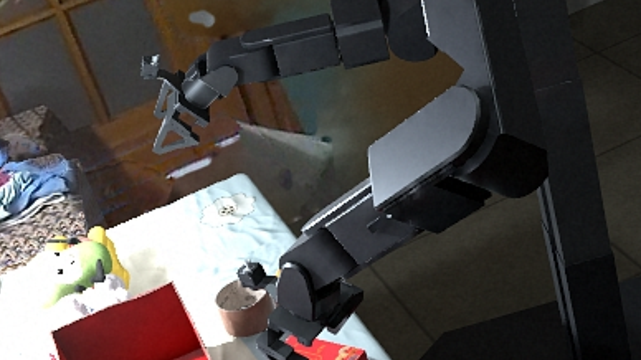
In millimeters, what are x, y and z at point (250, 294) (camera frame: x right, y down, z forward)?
(-102, 167, 1804)

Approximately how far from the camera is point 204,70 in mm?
2051

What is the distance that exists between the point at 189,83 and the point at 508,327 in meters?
0.793

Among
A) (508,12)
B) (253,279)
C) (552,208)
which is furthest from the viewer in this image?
(552,208)

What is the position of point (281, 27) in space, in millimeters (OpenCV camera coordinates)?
(-62, -247, 2022)

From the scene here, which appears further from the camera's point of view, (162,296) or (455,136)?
(162,296)

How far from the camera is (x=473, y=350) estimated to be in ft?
7.664

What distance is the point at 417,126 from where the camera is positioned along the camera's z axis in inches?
49.94

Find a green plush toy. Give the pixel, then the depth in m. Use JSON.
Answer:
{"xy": [66, 268], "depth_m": 1.825}

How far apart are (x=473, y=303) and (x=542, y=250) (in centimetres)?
23.7

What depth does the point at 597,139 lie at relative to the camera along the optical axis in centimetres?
330.9

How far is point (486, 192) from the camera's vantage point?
130.0cm

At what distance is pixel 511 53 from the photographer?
1275mm

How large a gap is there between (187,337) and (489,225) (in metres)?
1.502

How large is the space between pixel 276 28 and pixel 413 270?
1150 millimetres

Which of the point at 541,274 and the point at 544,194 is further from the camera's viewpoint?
the point at 541,274

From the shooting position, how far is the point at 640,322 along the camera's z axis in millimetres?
2273

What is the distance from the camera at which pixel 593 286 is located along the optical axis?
75.78 inches
